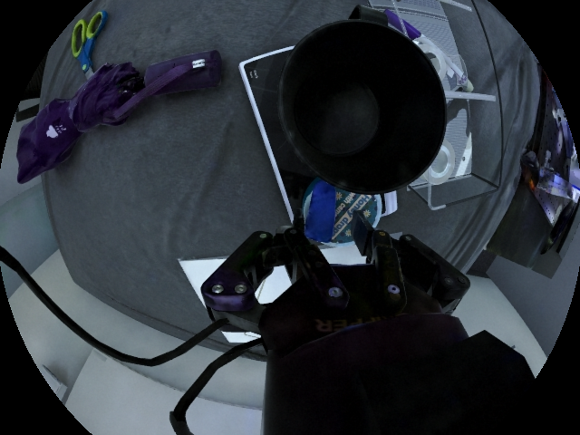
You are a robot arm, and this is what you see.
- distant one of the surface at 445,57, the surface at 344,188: the surface at 445,57
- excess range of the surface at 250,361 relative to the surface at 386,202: 18.6 centimetres
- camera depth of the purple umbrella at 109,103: 12.5 centimetres
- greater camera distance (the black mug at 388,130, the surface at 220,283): the black mug at 388,130
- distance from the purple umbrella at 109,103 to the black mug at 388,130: 26.3 centimetres
